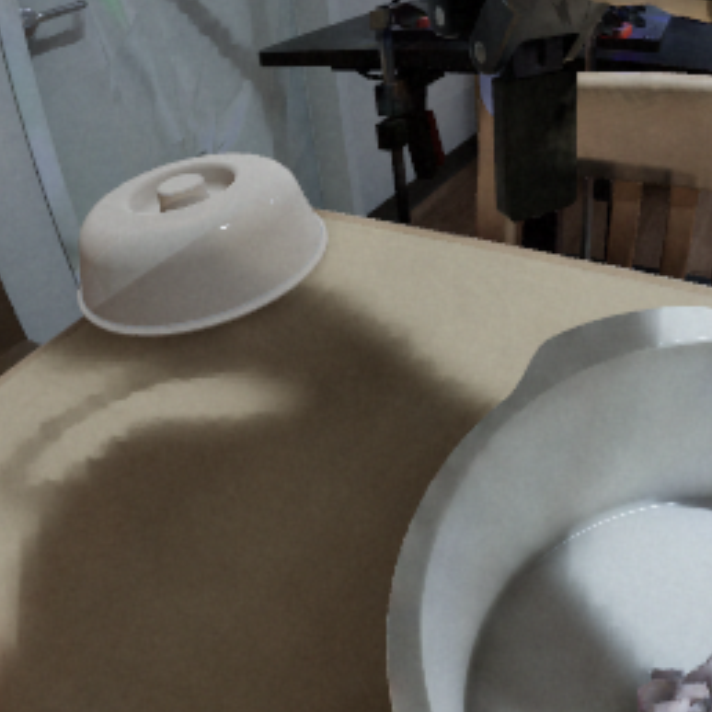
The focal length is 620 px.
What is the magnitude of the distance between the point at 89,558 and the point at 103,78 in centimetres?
126.8

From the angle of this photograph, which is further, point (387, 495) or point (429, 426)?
point (429, 426)

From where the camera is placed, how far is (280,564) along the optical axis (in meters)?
0.253

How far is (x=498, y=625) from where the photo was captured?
21.2 centimetres

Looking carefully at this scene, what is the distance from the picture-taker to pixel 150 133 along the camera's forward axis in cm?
137.9

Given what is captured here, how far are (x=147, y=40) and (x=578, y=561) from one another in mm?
1444

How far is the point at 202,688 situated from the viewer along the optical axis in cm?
21.1

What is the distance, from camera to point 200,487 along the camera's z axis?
0.960 ft

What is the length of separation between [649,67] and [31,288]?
45.12 inches

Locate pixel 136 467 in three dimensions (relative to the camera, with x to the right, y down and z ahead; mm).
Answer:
(-113, 59, 307)

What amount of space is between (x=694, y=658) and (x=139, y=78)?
1482 mm

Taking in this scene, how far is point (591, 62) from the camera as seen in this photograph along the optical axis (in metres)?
0.453

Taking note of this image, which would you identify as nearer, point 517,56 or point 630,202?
point 517,56

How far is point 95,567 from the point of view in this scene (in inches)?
10.22

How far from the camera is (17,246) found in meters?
1.085

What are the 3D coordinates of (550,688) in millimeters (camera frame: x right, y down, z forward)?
(64, 117, 188)

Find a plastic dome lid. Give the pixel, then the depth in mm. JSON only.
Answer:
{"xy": [189, 280], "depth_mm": 387}

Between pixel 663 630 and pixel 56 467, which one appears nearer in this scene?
pixel 663 630
